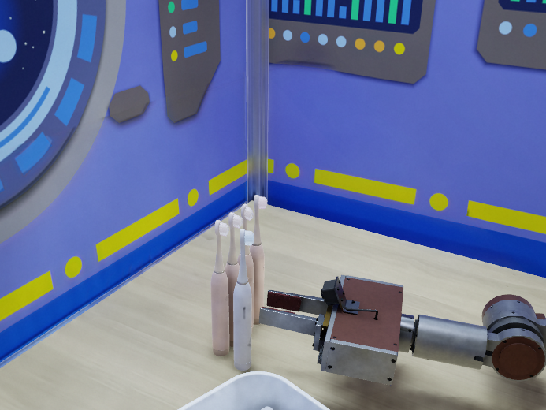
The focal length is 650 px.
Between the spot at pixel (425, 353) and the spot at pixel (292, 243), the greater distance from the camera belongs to the spot at pixel (292, 243).
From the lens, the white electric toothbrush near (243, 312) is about 0.835 metres away.
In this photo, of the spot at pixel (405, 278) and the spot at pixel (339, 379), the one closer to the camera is the spot at pixel (339, 379).
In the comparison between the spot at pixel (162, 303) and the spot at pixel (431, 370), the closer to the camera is the spot at pixel (431, 370).
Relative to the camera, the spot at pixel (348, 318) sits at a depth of 0.772 metres.
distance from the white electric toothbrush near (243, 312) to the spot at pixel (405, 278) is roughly 0.376 metres
